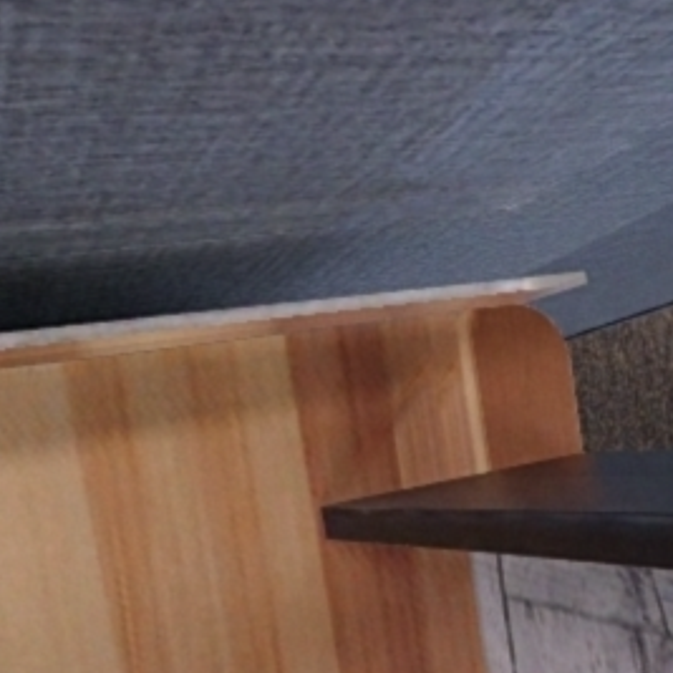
The spot at (x=472, y=356) has a depth from the camera of 24.9 centimeters.
The spot at (x=81, y=510) appears at a camera distance of 19.6 centimeters.
Measured from the camera, the spot at (x=114, y=608) is 19.5 centimeters away.
Of the spot at (x=389, y=336) and the spot at (x=127, y=641), the more distant from the viewpoint is the spot at (x=389, y=336).
The spot at (x=336, y=644) is at a depth of 21.7 centimeters.
As far as I can tell, the spot at (x=298, y=427) is 22.3 centimeters from the camera.
